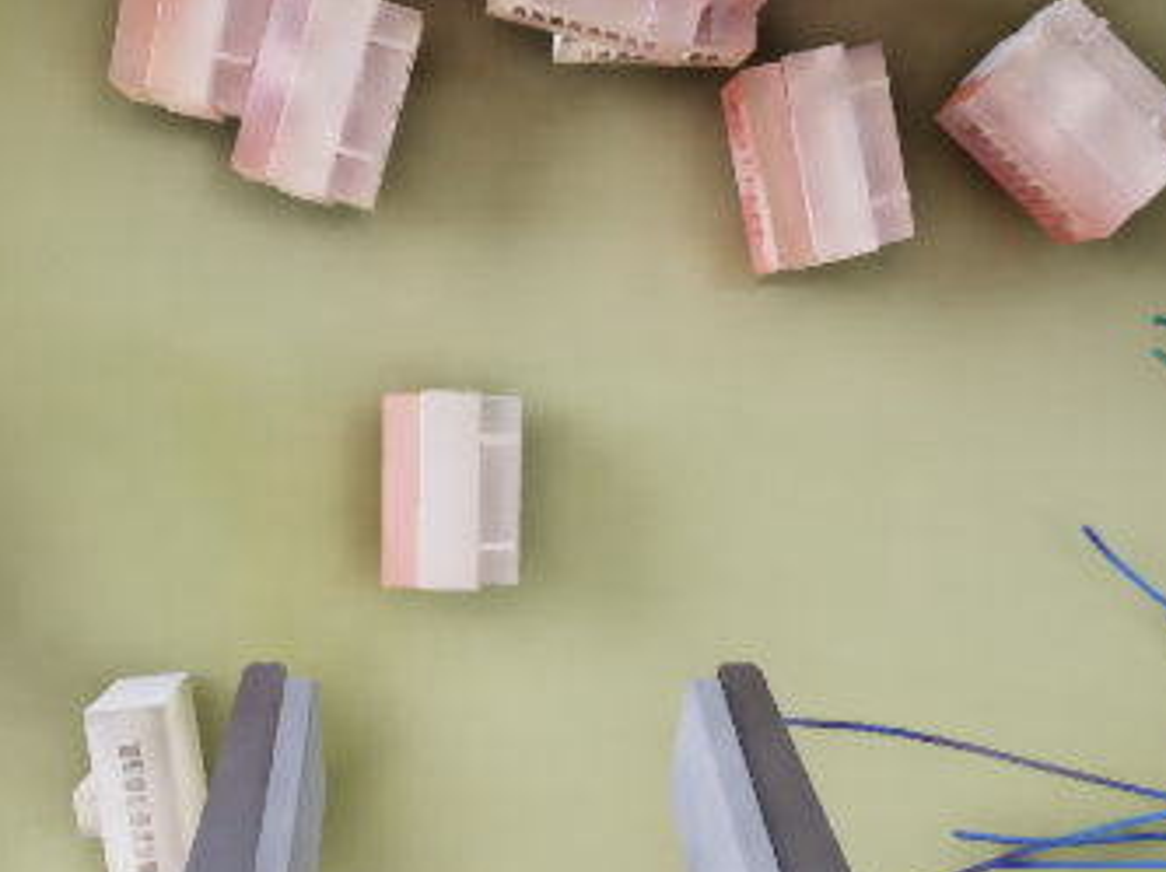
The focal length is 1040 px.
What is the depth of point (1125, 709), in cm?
17.8
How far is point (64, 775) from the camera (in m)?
0.18
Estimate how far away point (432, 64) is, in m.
0.17
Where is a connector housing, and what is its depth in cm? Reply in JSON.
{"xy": [320, 71], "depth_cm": 15.6}
